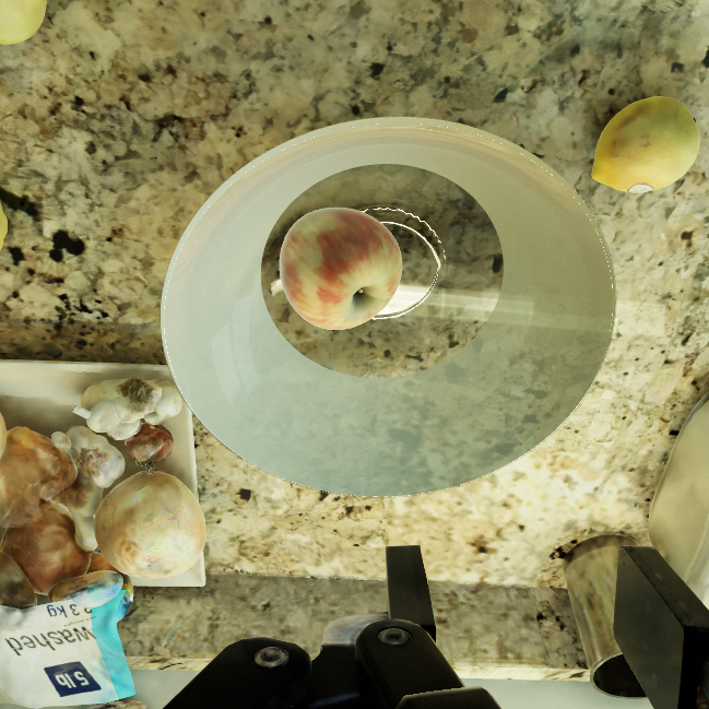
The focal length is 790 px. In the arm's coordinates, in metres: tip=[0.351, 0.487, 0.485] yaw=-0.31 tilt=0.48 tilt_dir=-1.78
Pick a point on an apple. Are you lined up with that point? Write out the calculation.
Apple: pixel (352, 256)
Spot straight below the gripper: (387, 39)
Gap right in the picture: about -0.025 m
Gap up in the picture: about -0.108 m
Picture right, in the arm's axes = (cos(yaw), sin(yaw)) = (cos(-0.31), sin(-0.31)) = (0.952, -0.305)
Picture up, in the arm's axes = (-sin(yaw), cos(yaw)) = (0.305, 0.952)
Move = gap right * picture right + gap up * picture up = -0.025 * (0.952, -0.305) + (-0.108) * (0.305, 0.952) = (-0.057, -0.095) m
New position = tip + move = (0.351, 0.487) + (-0.057, -0.095) = (0.294, 0.392) m
Distance to move = sqrt((-0.057)^2 + (-0.095)^2) = 0.111 m
Lined up (within 0.02 m)? 0.111 >= 0.02, so no
